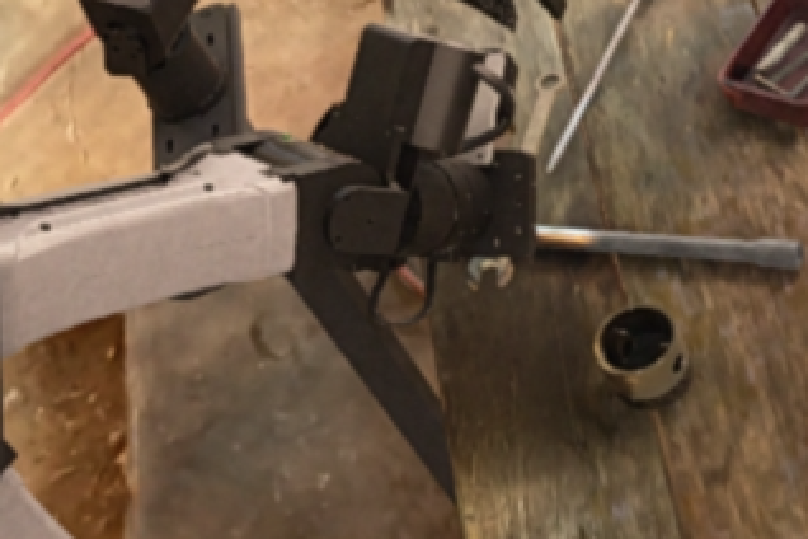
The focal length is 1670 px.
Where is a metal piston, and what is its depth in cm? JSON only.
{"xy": [651, 334], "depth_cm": 109.9}
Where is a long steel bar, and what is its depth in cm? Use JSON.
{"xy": [781, 252], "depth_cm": 110.3}
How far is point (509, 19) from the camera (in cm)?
114.0
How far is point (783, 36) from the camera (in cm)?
123.4
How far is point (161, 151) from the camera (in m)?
1.350
